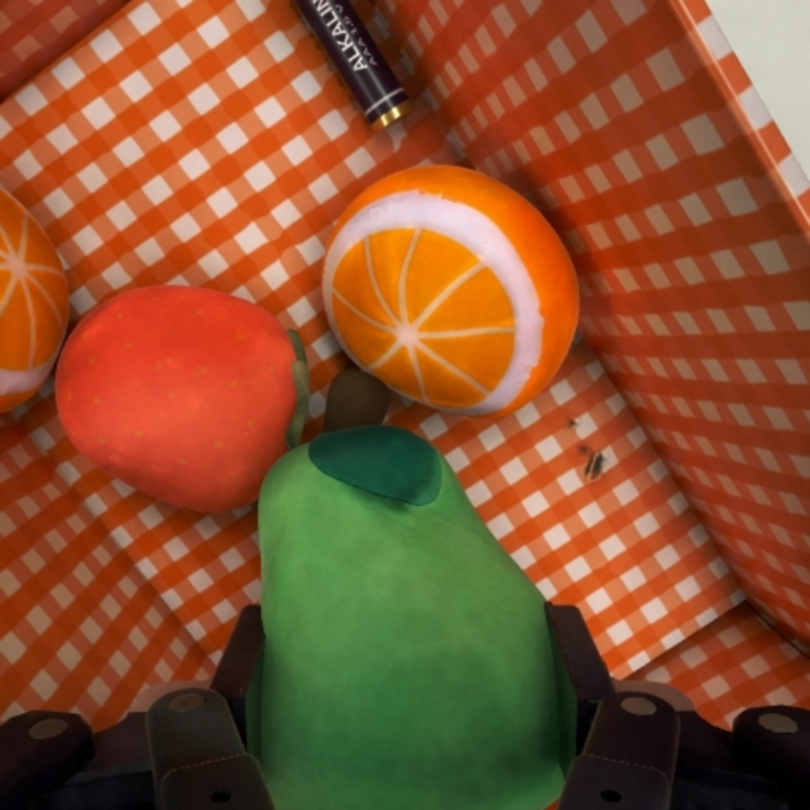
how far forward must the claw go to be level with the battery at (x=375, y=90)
3.5 cm.
